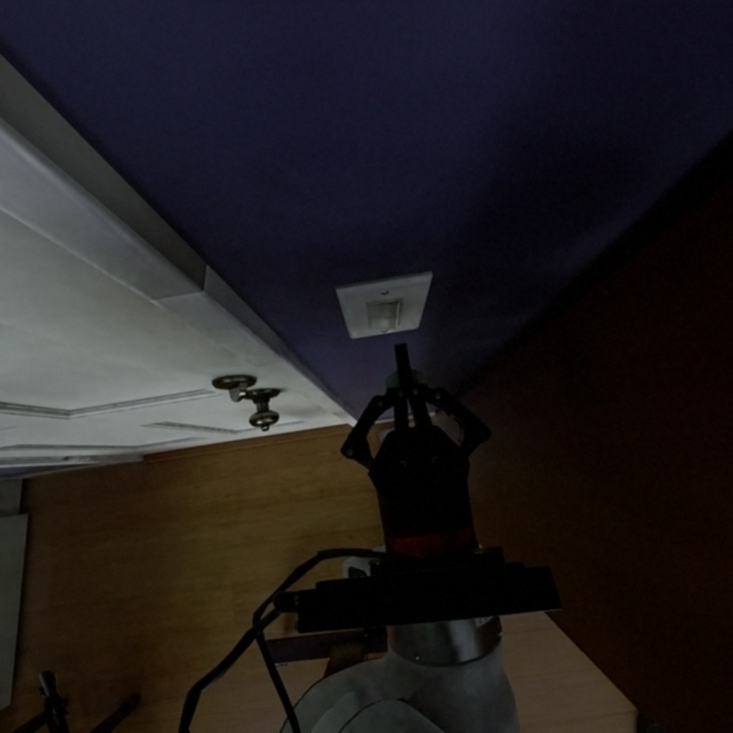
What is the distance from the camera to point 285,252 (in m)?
0.23

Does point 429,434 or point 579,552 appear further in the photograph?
point 579,552

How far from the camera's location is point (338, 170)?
0.561 feet

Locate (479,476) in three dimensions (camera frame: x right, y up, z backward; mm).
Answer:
(265, -258, -819)

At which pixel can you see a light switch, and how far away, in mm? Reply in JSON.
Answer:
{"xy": [354, 308], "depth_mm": 316}

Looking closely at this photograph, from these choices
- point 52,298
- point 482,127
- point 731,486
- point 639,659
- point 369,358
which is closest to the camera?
point 482,127

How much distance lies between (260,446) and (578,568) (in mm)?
1317

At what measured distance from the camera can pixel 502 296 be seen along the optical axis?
0.36 m

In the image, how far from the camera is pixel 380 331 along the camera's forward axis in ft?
1.27

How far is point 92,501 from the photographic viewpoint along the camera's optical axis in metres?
1.51

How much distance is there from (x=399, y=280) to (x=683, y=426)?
22.1 cm

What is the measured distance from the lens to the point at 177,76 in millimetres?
121

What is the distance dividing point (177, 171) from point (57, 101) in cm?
4.2

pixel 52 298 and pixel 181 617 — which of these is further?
pixel 181 617

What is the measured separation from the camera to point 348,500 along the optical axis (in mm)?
1438

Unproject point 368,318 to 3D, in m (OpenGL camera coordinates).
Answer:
(0.002, 0.048, -0.345)

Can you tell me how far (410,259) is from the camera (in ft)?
0.86

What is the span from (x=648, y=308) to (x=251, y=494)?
4.976ft
